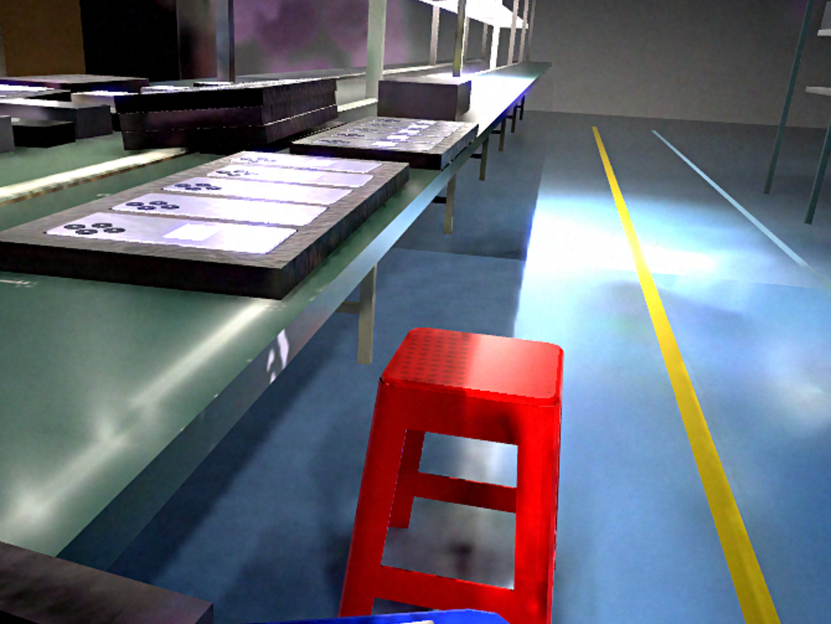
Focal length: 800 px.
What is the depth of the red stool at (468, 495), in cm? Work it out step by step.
Physical size ≈ 30.7 cm
Edge pixels: (362, 476), (557, 511)
Size in the image = sqrt((557 - 362)^2 + (511 - 476)^2) = 198 px
Depth = focal length * physical size / size in the image = 800 * 30.7 / 198 = 124.0 cm
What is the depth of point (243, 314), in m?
0.472
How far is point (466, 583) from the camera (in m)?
1.282
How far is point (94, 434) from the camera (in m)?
0.324
